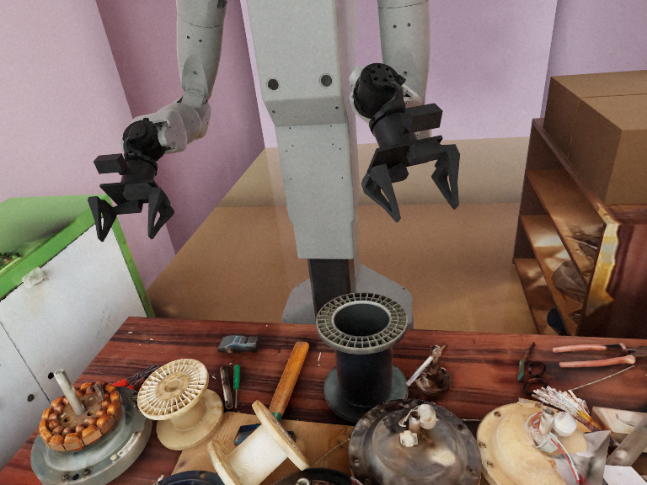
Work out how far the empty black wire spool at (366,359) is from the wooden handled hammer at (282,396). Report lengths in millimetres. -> 185
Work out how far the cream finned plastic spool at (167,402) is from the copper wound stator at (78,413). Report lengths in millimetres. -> 142
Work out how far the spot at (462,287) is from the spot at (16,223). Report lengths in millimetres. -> 1946
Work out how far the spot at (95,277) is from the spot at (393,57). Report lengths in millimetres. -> 1199
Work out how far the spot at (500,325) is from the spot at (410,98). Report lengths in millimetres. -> 1591
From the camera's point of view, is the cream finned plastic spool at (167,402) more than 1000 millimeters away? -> No.
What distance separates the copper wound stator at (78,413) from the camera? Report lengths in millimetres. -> 726
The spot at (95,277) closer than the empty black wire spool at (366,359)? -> No.
